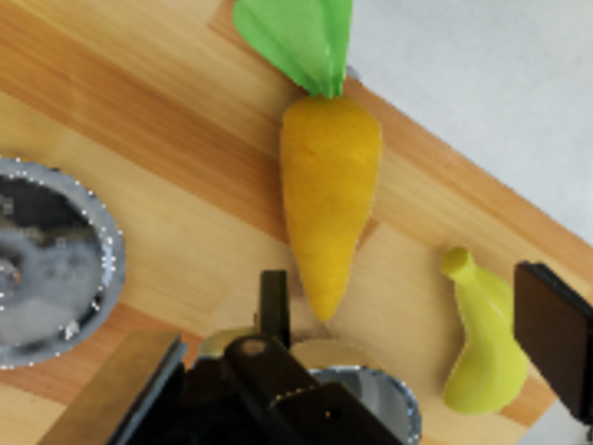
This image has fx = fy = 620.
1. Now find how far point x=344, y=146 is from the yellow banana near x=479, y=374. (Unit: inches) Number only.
6.2
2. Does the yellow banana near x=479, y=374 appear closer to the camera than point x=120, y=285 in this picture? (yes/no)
no
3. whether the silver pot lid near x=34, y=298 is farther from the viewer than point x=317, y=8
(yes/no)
yes
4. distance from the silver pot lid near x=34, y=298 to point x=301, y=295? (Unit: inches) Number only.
4.6
